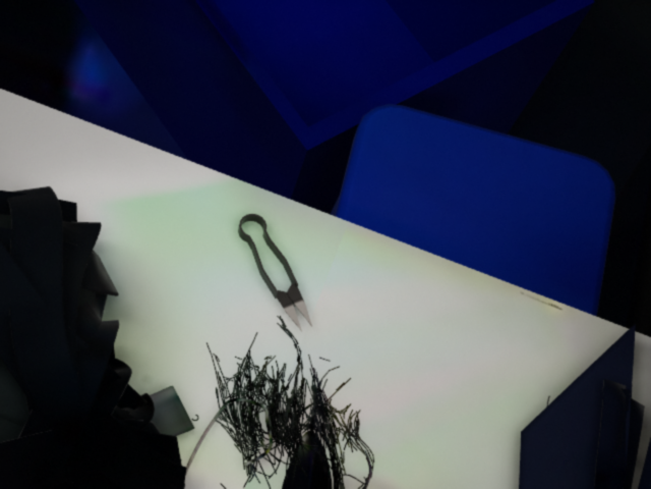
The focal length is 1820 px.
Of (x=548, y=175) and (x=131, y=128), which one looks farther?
(x=131, y=128)

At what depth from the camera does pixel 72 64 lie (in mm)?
2402

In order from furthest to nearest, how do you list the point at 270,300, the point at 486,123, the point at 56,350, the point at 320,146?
the point at 486,123 → the point at 320,146 → the point at 270,300 → the point at 56,350

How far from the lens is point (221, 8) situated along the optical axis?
245.9cm

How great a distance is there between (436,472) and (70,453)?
30.3cm

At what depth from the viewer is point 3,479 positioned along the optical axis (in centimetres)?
123.7

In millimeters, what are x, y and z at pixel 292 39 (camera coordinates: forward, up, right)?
(2455, 277, -45)

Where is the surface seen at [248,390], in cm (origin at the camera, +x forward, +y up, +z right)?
(140.9, -11.3, -6.0)

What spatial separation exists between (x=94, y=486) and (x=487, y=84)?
1050mm

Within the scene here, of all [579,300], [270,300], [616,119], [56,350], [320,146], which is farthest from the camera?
[616,119]

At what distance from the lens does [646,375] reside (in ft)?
4.843

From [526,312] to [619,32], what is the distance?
1176 millimetres

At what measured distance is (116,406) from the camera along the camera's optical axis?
132.4cm

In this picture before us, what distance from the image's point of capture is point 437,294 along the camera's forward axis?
1.480 metres

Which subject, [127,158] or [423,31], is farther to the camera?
[423,31]

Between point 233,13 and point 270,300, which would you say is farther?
point 233,13

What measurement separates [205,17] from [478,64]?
319 mm

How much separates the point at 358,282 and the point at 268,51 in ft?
3.325

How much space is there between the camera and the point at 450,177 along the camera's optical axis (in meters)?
1.868

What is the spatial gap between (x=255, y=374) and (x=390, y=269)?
0.490ft

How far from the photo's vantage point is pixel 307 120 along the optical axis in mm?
2397

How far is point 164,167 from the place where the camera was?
149.4 centimetres

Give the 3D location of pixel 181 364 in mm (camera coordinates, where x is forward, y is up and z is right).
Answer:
(1414, -93, -112)
